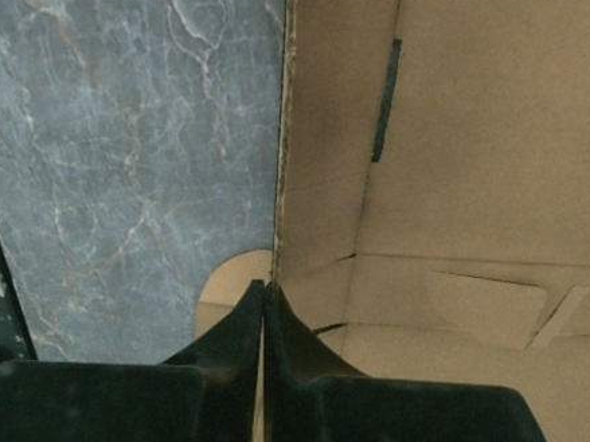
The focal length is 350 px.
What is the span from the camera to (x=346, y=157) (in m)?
0.183

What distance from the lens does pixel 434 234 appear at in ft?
0.718

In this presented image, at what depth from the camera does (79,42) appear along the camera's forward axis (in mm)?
166

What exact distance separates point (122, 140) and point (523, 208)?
0.230 m

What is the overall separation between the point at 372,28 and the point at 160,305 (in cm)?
21.3

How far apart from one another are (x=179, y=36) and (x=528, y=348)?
30.6cm

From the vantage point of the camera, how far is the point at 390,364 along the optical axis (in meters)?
0.274

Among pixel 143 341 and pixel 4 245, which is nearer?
pixel 4 245

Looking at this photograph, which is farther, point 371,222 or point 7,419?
point 371,222

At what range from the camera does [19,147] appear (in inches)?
7.45

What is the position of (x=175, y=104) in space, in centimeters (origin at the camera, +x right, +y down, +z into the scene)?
(-6.3, -6.0, 18.2)

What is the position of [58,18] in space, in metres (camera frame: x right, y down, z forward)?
(-0.111, -0.095, 0.161)

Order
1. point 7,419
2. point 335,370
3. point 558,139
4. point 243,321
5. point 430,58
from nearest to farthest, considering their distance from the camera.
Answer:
point 7,419 → point 335,370 → point 243,321 → point 430,58 → point 558,139

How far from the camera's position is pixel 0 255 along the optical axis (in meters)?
0.227

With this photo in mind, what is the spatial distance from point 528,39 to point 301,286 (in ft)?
0.552

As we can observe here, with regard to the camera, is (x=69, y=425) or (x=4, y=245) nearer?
(x=69, y=425)

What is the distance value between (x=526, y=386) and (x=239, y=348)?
0.994 feet

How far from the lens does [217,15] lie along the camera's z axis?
164 mm

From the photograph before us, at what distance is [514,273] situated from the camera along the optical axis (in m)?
0.234

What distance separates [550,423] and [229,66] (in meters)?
0.379

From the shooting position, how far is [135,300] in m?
0.244

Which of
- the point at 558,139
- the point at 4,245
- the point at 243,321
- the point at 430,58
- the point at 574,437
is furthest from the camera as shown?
the point at 574,437

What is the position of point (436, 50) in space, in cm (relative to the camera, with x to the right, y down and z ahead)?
(6.5, -8.0, 17.2)
